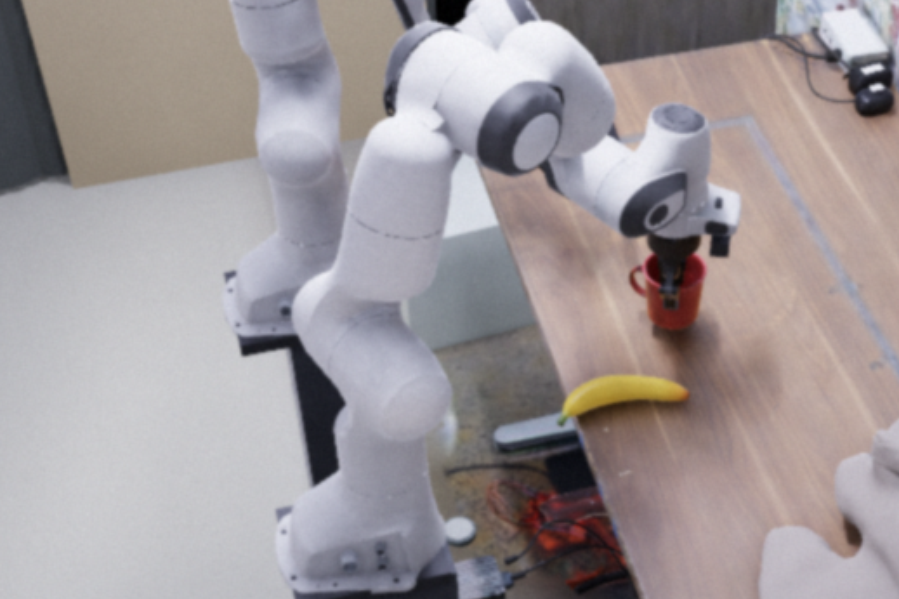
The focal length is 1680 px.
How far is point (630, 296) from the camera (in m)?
2.55
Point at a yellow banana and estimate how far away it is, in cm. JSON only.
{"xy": [610, 391], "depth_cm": 236.5}
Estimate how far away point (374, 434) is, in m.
1.96
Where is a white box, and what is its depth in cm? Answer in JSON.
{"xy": [844, 26], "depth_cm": 292.6}
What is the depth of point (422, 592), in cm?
221.1
